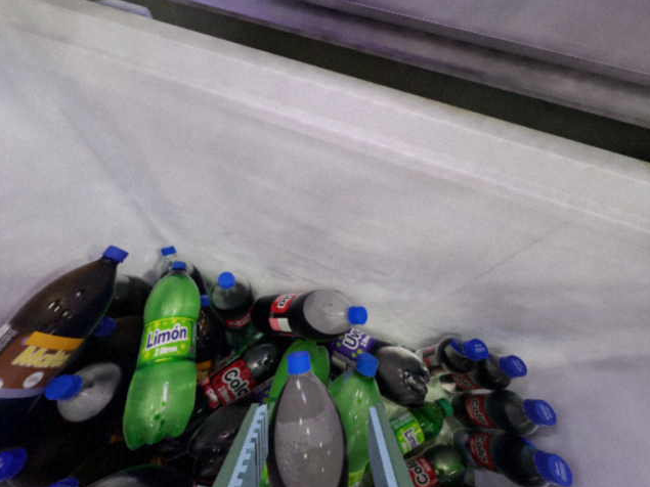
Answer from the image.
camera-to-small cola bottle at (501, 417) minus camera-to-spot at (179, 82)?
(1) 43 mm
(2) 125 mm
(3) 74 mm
2

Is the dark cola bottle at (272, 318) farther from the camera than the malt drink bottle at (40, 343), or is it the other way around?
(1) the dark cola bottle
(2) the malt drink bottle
1

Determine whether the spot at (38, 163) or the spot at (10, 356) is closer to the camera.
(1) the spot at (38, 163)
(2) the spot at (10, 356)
2

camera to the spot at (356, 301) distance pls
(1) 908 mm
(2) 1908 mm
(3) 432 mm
3

